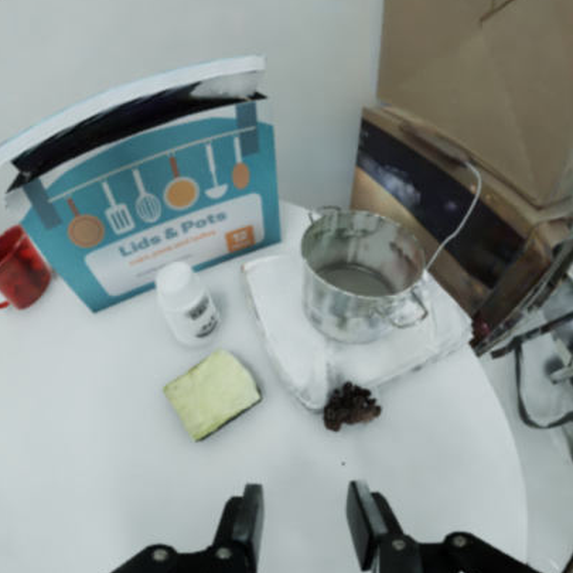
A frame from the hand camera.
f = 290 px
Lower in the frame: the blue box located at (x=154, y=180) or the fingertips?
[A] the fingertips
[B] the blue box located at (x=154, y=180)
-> [A] the fingertips
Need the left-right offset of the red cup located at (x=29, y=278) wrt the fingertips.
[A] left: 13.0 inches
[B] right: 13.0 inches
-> [A] left: 13.0 inches
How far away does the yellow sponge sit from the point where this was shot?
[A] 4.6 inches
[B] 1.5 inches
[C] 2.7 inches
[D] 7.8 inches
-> [D] 7.8 inches
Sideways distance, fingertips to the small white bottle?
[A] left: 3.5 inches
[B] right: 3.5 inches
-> [A] left: 3.5 inches
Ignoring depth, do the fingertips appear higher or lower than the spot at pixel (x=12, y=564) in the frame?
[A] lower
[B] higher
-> [B] higher
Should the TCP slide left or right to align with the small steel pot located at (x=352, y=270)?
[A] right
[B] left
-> [A] right
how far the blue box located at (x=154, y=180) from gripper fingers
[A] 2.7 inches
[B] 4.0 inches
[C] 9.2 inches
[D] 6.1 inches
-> [C] 9.2 inches
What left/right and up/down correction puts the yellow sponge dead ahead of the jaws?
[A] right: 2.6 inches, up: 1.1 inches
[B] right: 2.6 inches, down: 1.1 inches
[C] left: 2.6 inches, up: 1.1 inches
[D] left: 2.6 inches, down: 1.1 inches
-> [C] left: 2.6 inches, up: 1.1 inches
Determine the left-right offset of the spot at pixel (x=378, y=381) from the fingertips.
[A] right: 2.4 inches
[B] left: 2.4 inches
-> [A] right: 2.4 inches
